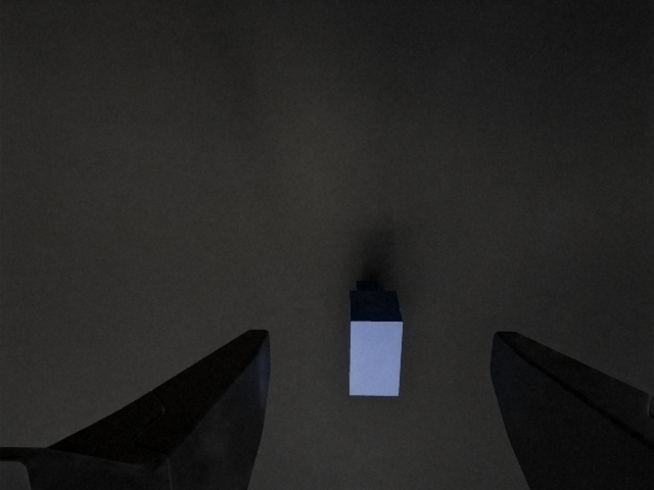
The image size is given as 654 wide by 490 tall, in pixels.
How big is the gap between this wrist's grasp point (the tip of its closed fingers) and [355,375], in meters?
0.018

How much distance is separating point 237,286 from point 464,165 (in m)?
0.070

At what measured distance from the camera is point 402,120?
5.11 inches

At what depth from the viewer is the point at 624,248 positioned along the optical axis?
0.463 feet

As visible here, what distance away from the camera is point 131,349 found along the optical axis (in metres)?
0.157

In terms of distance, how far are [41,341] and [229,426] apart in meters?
0.103

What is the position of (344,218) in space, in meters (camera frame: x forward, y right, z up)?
(0.140, 0.005, 0.007)

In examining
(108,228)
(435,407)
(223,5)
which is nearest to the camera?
(223,5)

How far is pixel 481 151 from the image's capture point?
13.2 cm

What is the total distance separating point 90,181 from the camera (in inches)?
5.40

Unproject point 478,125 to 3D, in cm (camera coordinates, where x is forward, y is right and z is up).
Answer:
(13.0, 3.8, 3.0)

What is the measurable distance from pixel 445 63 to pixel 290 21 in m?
0.038

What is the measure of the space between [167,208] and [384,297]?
0.062 m

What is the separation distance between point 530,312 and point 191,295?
97 mm

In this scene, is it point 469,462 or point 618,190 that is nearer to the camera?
point 618,190

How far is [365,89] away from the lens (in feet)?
0.417

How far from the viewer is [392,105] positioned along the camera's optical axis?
0.128 metres

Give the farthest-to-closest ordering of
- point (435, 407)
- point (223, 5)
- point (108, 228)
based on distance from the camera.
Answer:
1. point (435, 407)
2. point (108, 228)
3. point (223, 5)

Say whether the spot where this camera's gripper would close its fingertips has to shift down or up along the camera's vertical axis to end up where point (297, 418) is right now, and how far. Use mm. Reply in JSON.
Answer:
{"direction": "down", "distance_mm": 31}

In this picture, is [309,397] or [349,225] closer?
[349,225]

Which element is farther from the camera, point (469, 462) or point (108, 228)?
point (469, 462)

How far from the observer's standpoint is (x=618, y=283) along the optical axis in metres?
0.145

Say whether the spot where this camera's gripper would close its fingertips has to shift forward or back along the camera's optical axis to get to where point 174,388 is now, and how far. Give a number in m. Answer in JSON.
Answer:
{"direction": "back", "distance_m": 0.034}

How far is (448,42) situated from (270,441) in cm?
12.9

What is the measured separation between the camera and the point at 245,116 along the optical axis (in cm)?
13.0

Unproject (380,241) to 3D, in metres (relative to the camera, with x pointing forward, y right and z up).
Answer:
(0.142, 0.015, 0.001)

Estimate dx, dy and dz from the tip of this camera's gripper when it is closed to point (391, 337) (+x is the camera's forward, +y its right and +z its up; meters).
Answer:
(0.012, 0.004, 0.002)
